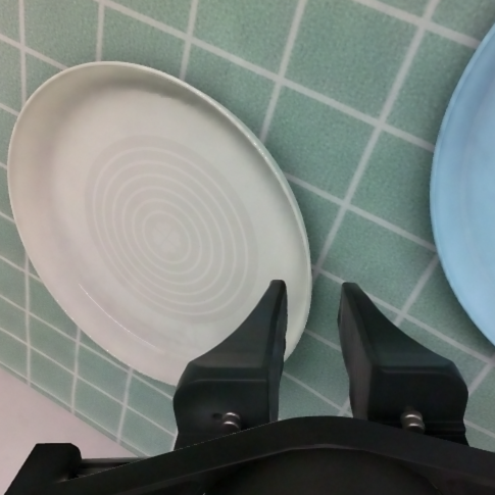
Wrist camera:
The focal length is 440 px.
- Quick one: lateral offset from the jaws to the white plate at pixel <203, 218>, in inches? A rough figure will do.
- 2 inches to the left.
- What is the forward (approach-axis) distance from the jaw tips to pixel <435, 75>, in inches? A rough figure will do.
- 1 inch.
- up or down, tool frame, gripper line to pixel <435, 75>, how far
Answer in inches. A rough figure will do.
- 3 inches up.
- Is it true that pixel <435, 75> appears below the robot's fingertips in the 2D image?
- No.
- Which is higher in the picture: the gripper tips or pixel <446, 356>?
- The gripper tips.
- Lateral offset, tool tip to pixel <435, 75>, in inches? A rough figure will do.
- 2 inches to the right.
